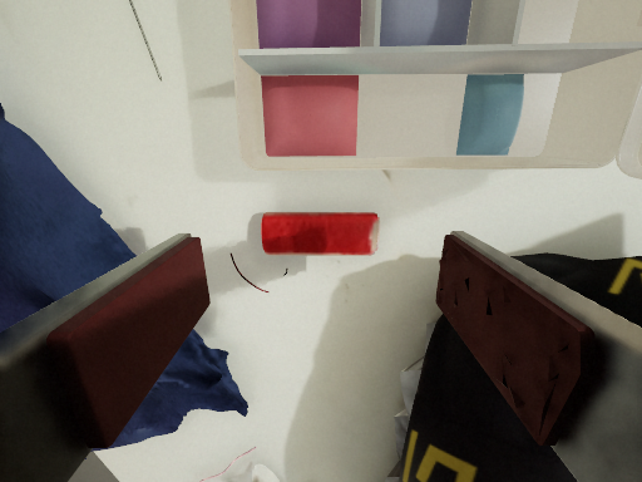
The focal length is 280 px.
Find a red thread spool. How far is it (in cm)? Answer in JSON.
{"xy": [311, 229], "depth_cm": 11.9}
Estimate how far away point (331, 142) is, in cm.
10.9
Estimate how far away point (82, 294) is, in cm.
4.5
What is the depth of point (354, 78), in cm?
10.7
